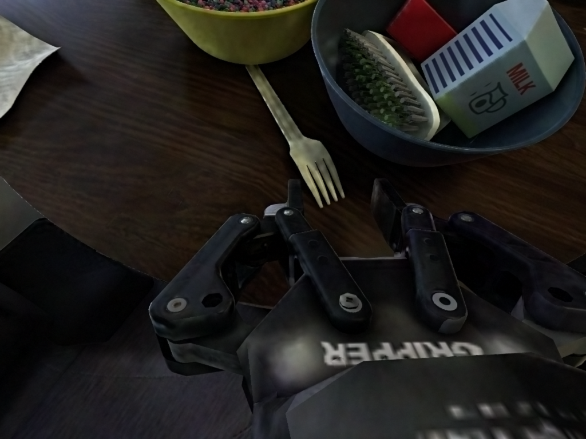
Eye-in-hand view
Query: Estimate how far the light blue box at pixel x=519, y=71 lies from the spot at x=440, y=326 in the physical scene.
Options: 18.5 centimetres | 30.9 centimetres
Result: 18.5 centimetres
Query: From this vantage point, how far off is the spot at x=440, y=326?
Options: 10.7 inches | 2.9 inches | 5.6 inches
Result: 2.9 inches
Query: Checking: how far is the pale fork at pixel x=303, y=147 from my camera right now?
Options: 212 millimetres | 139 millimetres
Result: 212 millimetres
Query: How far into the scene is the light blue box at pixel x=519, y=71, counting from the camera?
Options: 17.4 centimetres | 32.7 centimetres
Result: 17.4 centimetres
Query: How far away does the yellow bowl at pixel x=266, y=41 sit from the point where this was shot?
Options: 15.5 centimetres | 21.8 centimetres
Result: 21.8 centimetres
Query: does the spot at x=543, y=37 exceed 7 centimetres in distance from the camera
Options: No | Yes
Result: Yes
